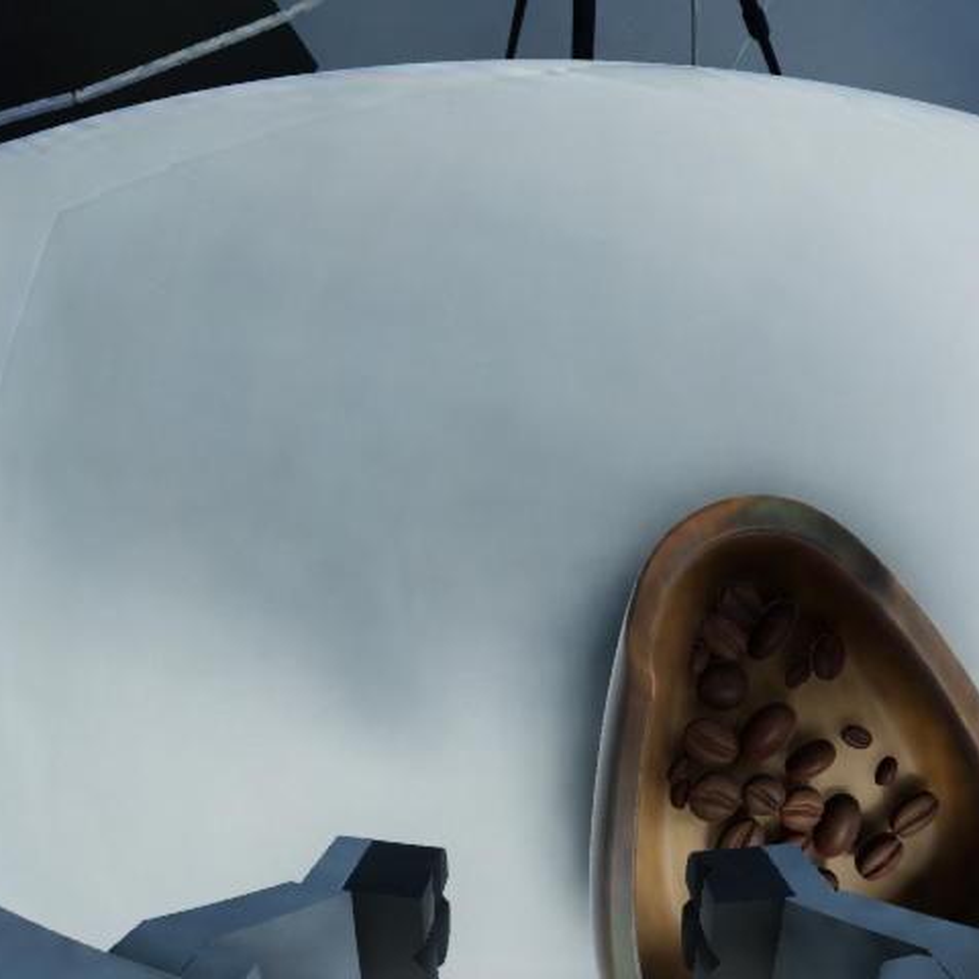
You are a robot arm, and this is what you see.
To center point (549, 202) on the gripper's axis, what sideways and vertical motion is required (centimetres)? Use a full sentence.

For a straight-on approach to point (549, 202), shift the end effector 0.3 centimetres to the left and 11.3 centimetres up.

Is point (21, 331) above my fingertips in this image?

Yes.

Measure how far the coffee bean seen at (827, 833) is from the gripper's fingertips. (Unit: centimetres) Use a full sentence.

Right now, the coffee bean seen at (827, 833) is 4.5 centimetres from the gripper tips.

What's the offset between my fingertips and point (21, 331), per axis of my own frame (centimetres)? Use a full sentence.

From the current fingertip position, point (21, 331) is reached by moving 14.6 centimetres to the left, 10.1 centimetres up and 4.4 centimetres forward.

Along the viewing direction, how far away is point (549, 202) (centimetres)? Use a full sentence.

Point (549, 202) sits 11.8 centimetres from the camera.

